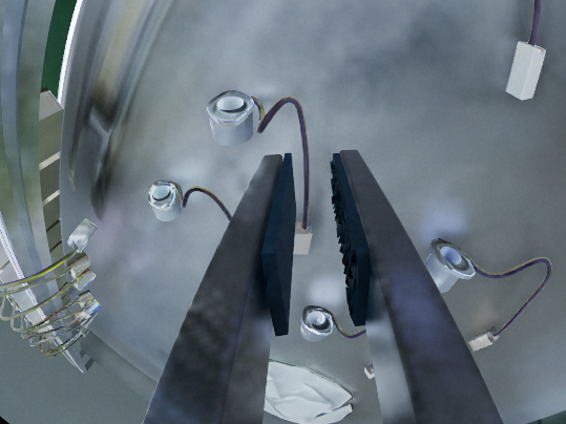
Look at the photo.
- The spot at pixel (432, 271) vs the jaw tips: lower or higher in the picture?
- lower
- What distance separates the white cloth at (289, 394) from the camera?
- 33.3 centimeters
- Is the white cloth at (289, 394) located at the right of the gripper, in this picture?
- no
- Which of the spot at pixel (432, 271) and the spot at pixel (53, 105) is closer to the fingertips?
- the spot at pixel (432, 271)
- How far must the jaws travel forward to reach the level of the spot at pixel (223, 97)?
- 6.6 centimeters
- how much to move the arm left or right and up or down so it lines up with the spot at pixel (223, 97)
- 4.6 centimeters to the left, then 2.1 centimeters up
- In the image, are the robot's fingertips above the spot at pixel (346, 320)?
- yes
